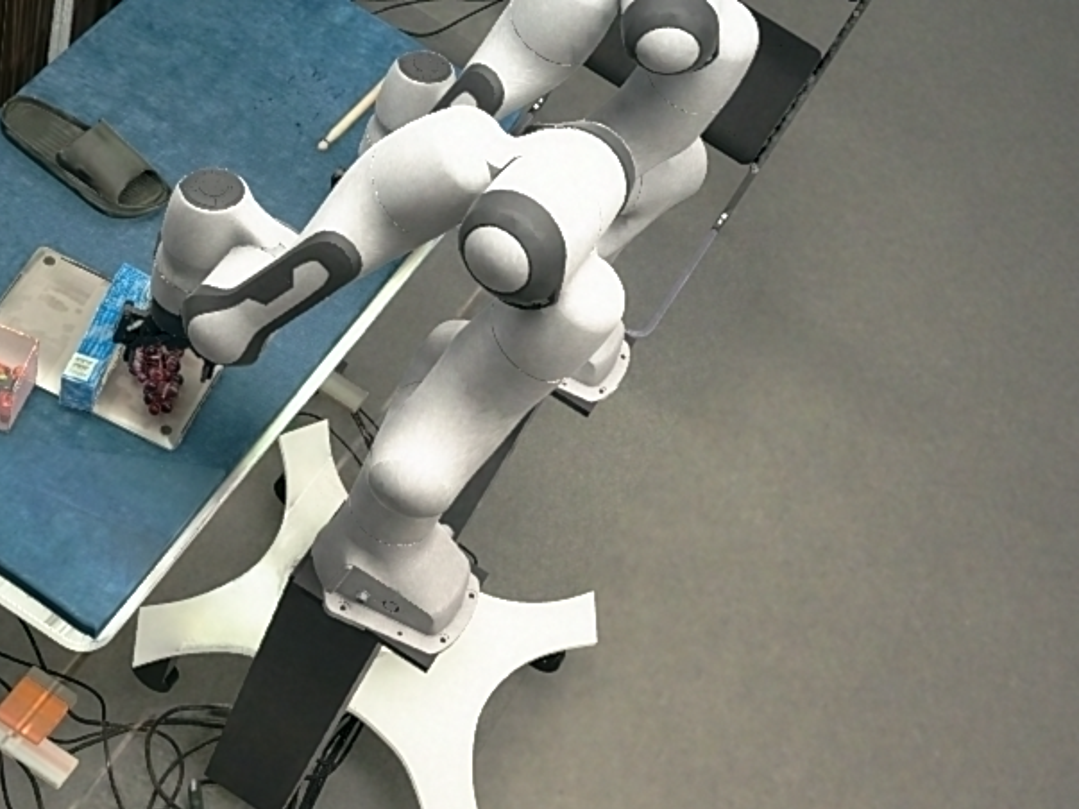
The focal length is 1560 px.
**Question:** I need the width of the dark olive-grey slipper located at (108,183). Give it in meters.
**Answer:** I'd say 0.11 m.

